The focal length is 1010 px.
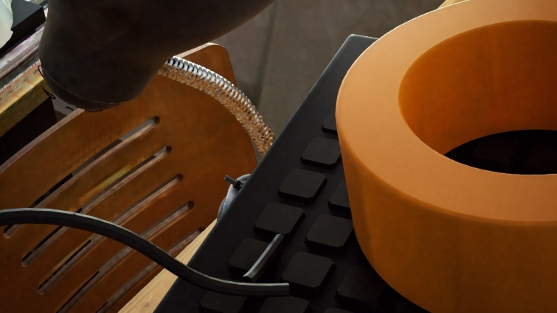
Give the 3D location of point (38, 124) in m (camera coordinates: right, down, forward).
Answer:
(-0.290, -0.039, 1.220)

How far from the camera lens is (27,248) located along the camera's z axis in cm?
100.8

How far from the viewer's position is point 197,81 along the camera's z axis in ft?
1.680

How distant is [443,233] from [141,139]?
2.720ft

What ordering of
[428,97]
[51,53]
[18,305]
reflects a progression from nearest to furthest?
1. [428,97]
2. [51,53]
3. [18,305]

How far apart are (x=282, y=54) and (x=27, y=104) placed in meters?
0.667

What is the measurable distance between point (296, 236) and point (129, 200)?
2.522ft

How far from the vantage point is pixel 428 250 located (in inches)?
11.04

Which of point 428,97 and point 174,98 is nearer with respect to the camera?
point 428,97

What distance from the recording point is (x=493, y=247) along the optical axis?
266 millimetres

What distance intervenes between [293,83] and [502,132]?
55.54 inches

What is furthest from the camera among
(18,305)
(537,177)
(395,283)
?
(18,305)

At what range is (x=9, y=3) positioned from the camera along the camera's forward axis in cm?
118.5

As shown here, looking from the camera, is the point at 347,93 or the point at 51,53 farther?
the point at 51,53

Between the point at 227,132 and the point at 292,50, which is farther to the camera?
the point at 292,50

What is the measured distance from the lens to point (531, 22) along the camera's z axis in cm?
33.1

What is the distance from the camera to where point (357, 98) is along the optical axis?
0.311 metres

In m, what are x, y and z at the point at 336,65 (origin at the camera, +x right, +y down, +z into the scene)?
(0.024, -0.037, 0.414)

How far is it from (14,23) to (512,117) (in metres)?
0.896

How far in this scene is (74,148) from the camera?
3.363 feet

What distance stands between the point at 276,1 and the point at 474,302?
1424 millimetres

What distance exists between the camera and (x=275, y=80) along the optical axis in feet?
5.894

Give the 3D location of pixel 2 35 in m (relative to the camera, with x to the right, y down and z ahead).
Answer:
(-0.308, -0.136, 1.130)
